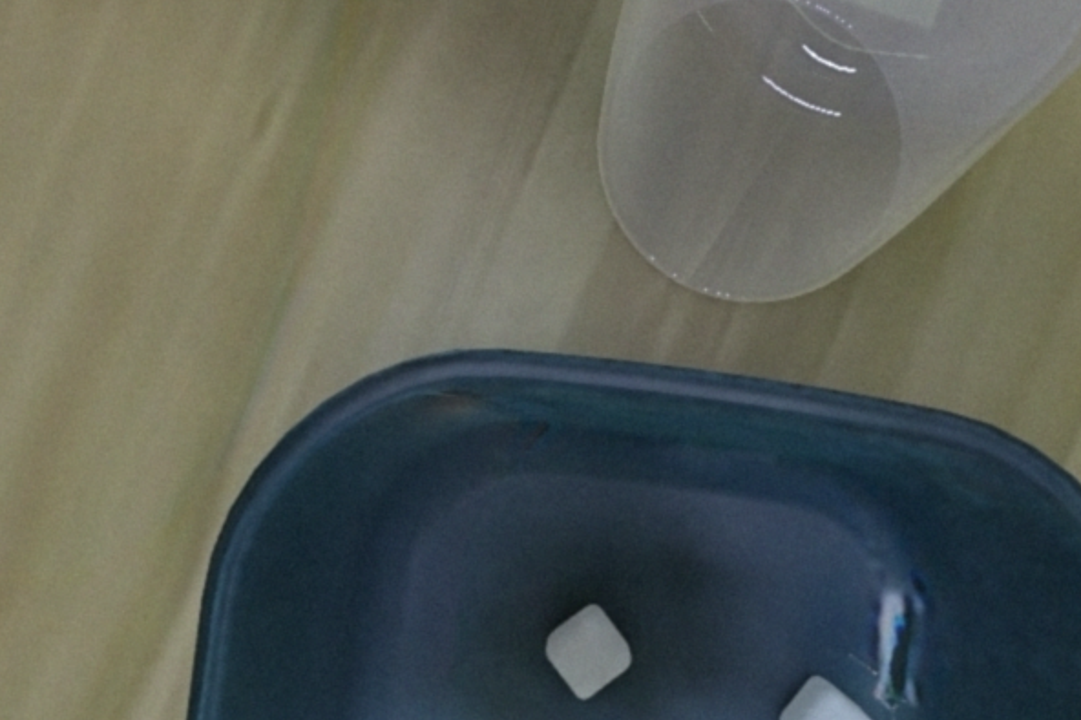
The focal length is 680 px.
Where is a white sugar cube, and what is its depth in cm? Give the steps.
Pixel: (585, 642)
Edges: (566, 621), (609, 680)
Apparent size = √((609 - 566)² + (680 - 621)²) = 73 px
Physical size ≈ 1.7 cm
Depth = focal length × physical size / apparent size = 680 × 1.7 / 73 = 15.8 cm
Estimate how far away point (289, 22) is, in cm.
17.8
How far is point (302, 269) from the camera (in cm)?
17.8
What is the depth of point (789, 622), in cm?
17.5
